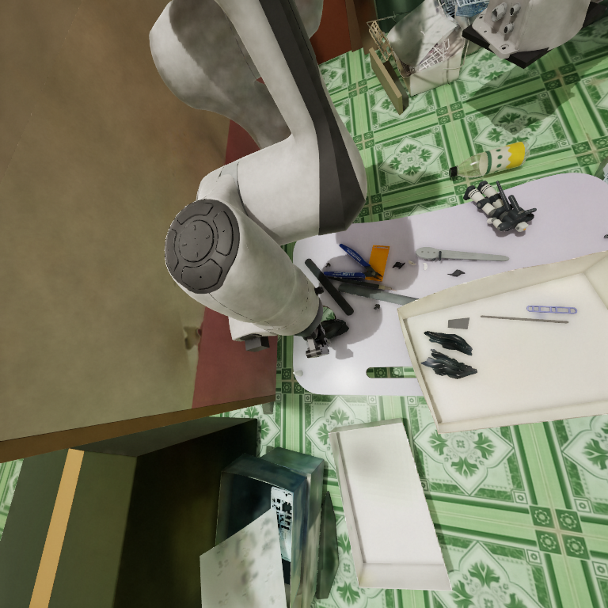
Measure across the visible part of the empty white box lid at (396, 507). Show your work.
True size ≈ 20.6 cm
Opposite edges: (345, 518), (426, 502)
Apparent size = sqrt((426 - 345)^2 + (518 - 502)^2) = 83 px
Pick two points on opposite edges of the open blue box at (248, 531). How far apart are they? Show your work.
True size ≈ 20.6 cm
Opposite edges: (216, 529), (303, 535)
Apparent size = sqrt((303 - 216)^2 + (535 - 529)^2) = 87 px
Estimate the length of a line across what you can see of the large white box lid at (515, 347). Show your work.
True size ≈ 22.1 cm
Opposite edges: (500, 273), (531, 423)
Apparent size = sqrt((531 - 500)^2 + (423 - 273)^2) = 153 px
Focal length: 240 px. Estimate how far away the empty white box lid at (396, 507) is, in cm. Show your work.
Distance from the camera = focal length * true size / apparent size = 240 * 20.6 / 83 = 59.6 cm
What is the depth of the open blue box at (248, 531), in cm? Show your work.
Distance from the camera = focal length * true size / apparent size = 240 * 20.6 / 87 = 56.8 cm
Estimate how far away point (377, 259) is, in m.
0.525
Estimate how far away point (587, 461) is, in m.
0.515
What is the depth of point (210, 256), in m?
0.169
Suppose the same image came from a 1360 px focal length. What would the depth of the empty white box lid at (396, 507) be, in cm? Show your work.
Distance from the camera = focal length * true size / apparent size = 1360 * 20.6 / 83 = 337.5 cm
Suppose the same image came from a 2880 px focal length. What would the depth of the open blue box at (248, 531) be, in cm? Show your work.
Distance from the camera = focal length * true size / apparent size = 2880 * 20.6 / 87 = 681.9 cm
